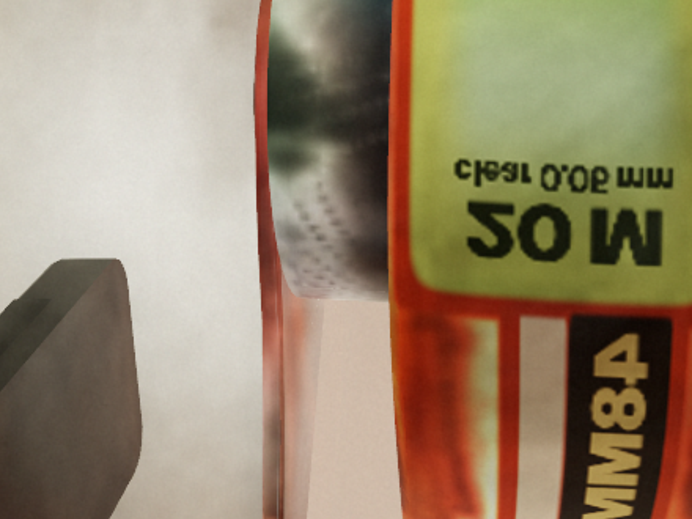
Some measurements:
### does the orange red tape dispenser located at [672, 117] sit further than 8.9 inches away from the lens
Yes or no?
No

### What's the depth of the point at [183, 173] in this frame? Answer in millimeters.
167 millimeters

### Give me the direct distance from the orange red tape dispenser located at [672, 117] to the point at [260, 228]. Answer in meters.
0.045 meters

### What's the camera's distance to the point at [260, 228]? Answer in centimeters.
12.5 centimeters

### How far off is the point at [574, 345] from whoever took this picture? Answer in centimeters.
10.3 centimeters

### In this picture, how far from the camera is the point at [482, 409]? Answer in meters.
0.108 meters

